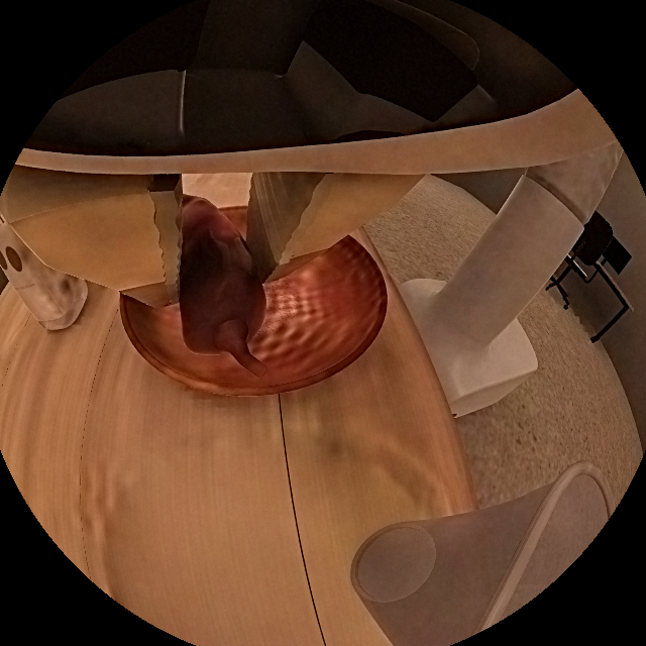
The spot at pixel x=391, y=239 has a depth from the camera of 134cm.
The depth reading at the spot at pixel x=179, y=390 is 15cm.
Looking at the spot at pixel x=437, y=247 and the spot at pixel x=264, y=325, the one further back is the spot at pixel x=437, y=247.
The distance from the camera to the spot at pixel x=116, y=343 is 15cm.
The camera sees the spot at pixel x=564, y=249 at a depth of 24cm.
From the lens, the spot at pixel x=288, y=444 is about 14cm away.
